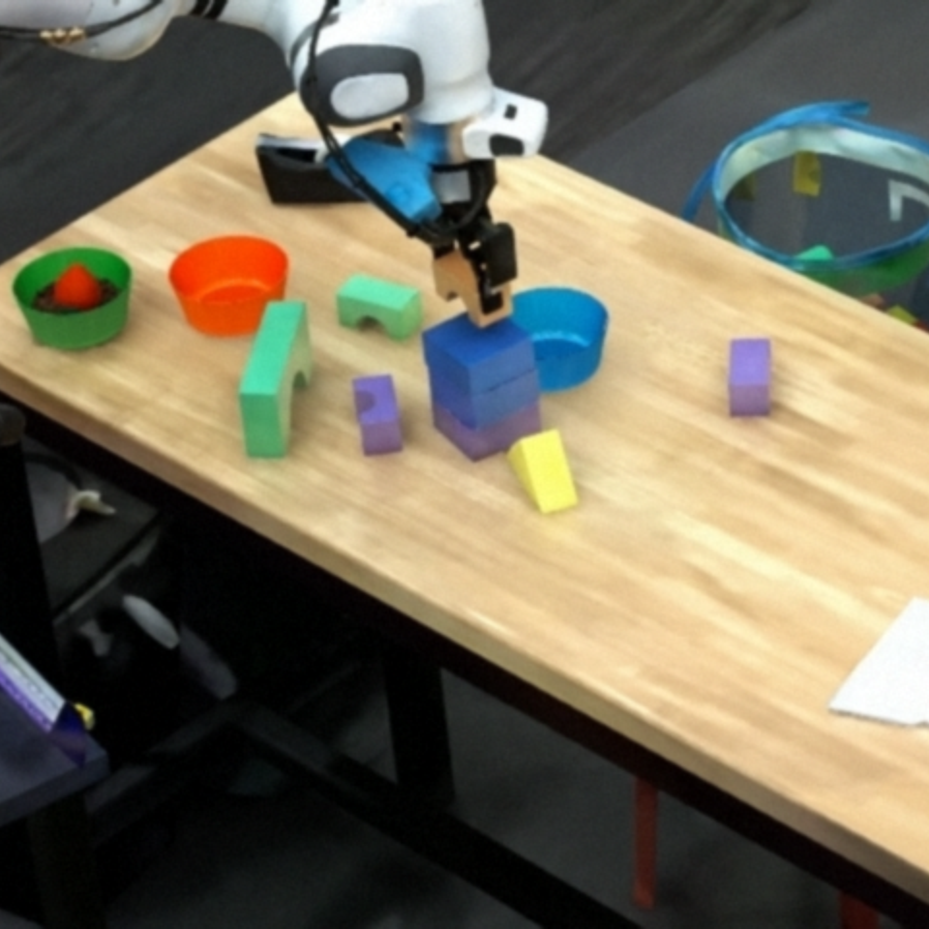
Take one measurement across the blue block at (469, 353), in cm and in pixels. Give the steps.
Real span ~ 9.0 cm
Opposite edges: (434, 371), (520, 328)
Span in pixels = sqrt((520 - 434)**2 + (371 - 328)**2) = 96 px
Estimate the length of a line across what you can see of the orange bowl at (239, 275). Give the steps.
Real span ~ 11.7 cm
Opposite edges: (172, 286), (284, 286)
Span in pixels = 284 - 172 = 112 px
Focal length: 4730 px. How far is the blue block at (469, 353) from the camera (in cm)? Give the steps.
Distance = focal length * real span / span in pixels = 4730 * 9.0 / 96 = 443.4 cm
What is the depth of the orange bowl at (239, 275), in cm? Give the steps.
Distance = focal length * real span / span in pixels = 4730 * 11.7 / 112 = 494.1 cm
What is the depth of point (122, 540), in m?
5.172
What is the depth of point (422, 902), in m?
5.440
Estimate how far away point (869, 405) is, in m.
4.461
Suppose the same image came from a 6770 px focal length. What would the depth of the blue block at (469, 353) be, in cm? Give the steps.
Distance = focal length * real span / span in pixels = 6770 * 9.0 / 96 = 634.7 cm
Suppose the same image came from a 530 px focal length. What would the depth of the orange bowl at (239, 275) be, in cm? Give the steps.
Distance = focal length * real span / span in pixels = 530 * 11.7 / 112 = 55.4 cm
